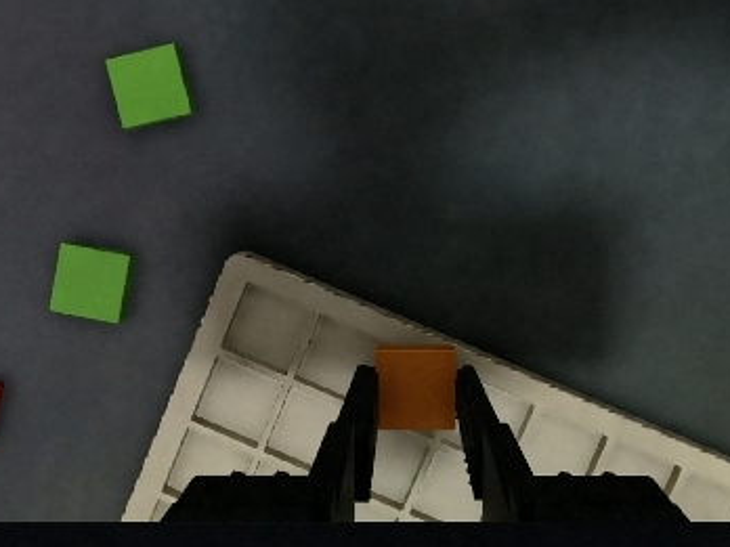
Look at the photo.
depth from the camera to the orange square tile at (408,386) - 14.5cm
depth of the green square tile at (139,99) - 15.3cm
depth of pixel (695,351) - 15.9cm
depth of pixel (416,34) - 14.0cm
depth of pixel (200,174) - 16.2cm
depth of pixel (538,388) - 16.2cm
